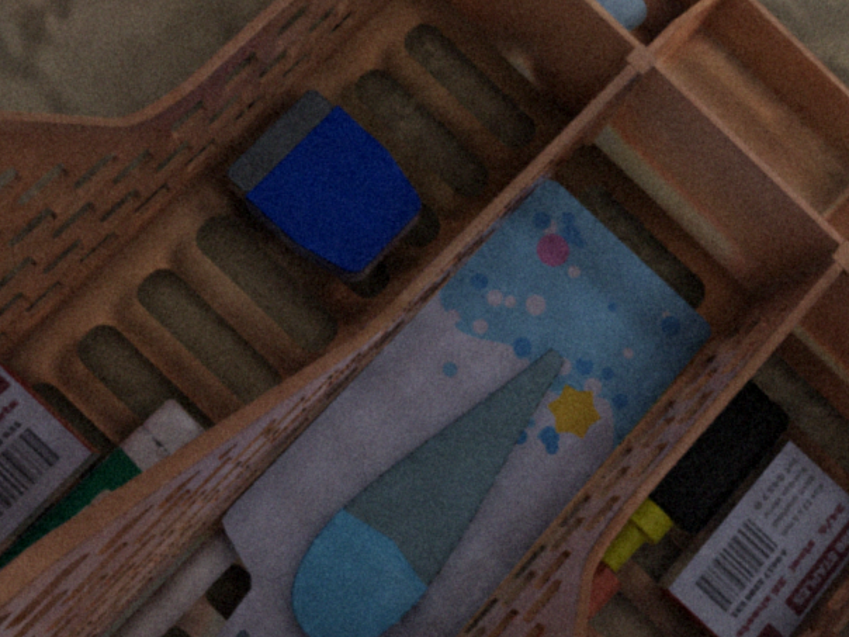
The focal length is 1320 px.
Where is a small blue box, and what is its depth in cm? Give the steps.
Pixel: (339, 201)
Edge pixels: (267, 129), (389, 251)
Span in the image = sqrt((389 - 267)^2 + (251 - 129)^2) = 173 px
Real span: about 5.4 cm
Depth = focal length * real span / span in the image = 1320 * 5.4 / 173 = 41.2 cm
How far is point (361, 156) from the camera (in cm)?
41.9
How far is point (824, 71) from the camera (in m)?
0.44
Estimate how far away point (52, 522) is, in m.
0.38
